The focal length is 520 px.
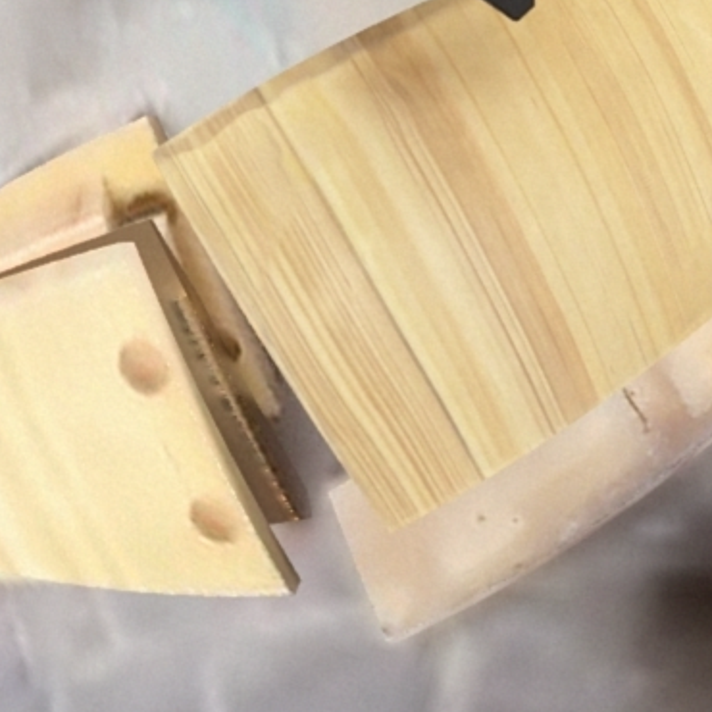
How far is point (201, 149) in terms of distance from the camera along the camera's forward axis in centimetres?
24.4

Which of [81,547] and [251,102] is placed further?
[81,547]

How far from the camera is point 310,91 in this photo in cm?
24.2

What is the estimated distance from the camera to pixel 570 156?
10.27 inches

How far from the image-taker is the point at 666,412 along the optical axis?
0.921ft

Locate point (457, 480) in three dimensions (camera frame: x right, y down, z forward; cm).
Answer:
(6.0, 7.4, 30.0)

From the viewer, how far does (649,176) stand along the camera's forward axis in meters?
0.27

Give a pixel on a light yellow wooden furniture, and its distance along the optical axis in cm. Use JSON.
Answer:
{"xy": [412, 247], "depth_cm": 26.6}

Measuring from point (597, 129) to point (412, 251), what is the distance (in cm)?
13.3

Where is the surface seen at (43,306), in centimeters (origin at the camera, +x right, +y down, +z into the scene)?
(-20.2, -2.8, 29.5)

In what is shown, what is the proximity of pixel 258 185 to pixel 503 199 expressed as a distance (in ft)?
0.43

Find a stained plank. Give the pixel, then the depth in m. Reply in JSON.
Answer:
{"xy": [599, 445], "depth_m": 0.290}

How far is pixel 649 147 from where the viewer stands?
263 millimetres

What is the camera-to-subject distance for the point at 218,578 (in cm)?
32.6

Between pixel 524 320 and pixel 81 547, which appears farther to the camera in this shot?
pixel 81 547

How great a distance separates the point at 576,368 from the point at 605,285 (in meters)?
0.05

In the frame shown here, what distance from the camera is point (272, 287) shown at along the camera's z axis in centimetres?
26.5

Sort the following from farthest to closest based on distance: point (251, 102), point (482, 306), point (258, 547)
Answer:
1. point (258, 547)
2. point (482, 306)
3. point (251, 102)

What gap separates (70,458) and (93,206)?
0.598ft
